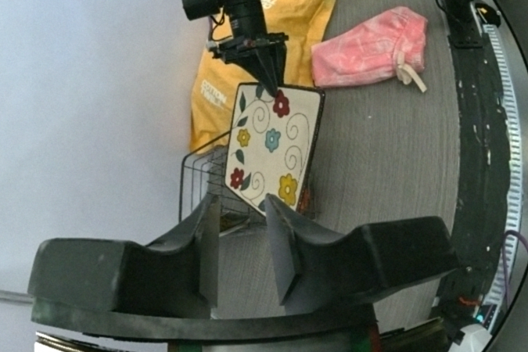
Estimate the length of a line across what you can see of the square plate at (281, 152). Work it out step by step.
True size: about 21.4 cm
Edges: (259, 215), (282, 83)
Size in pixels = sqrt((282 - 259)^2 + (215 - 83)^2) = 134 px
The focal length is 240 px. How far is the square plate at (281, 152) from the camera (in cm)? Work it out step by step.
Depth = focal length * true size / size in pixels = 240 * 21.4 / 134 = 38.3 cm
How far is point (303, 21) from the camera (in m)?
0.553
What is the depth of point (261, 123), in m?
0.400
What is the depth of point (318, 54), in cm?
51.4
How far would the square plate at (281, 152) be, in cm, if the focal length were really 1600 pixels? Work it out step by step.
Depth = focal length * true size / size in pixels = 1600 * 21.4 / 134 = 255.5 cm
